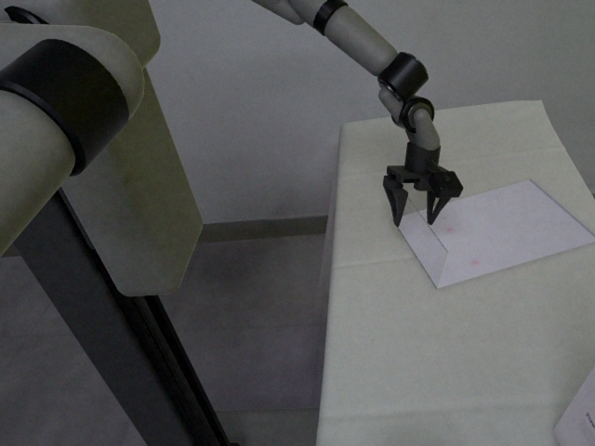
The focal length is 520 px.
[INFO] nearer the camera, point column 169, row 206 or point column 52, row 137: Point column 52, row 137
[INFO] point column 112, row 300 distance from viewpoint: 79.4 cm
[INFO] distance between point column 484, row 231 and point column 145, row 198: 60.9 cm
[INFO] depth to point column 145, row 198: 64.7 cm
[INFO] lens-to-point column 126, row 386 distance: 92.3 cm
[INFO] point column 143, row 118 range from camera: 66.1 cm
